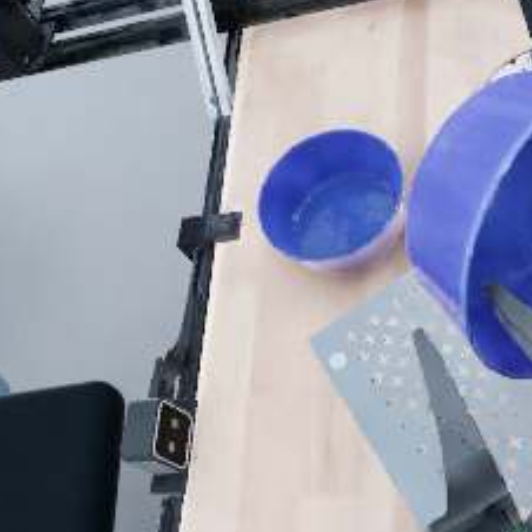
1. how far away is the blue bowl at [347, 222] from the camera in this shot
667 mm.
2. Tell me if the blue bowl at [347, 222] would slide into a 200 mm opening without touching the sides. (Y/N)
Y.
